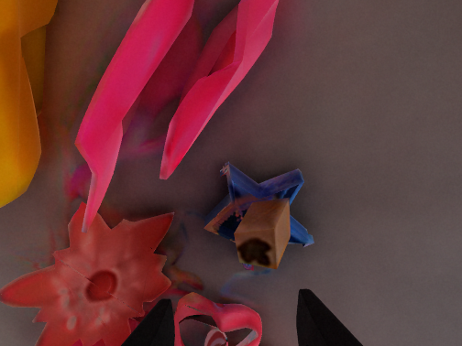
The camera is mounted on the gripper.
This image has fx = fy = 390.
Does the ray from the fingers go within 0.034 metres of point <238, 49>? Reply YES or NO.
NO

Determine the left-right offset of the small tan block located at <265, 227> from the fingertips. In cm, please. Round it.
Right 1 centimetre

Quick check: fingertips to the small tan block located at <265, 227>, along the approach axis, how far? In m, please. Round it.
Around 0.03 metres

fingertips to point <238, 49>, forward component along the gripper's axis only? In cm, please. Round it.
Around 4 centimetres

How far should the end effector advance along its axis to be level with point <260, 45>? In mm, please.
Around 51 millimetres

